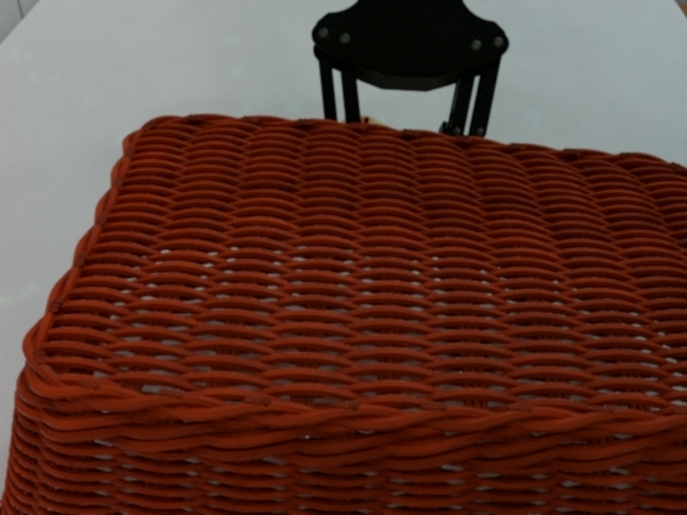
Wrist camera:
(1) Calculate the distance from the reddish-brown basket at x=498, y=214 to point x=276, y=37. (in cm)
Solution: ~39.7 cm
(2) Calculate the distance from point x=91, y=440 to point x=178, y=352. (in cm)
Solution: ~3.3 cm
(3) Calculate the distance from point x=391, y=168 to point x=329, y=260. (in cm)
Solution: ~5.7 cm
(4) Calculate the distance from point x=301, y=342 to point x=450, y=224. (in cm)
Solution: ~7.5 cm
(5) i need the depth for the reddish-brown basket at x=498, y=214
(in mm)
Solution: Around 256 mm.
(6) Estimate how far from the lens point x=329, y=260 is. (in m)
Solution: It's 0.234 m away.
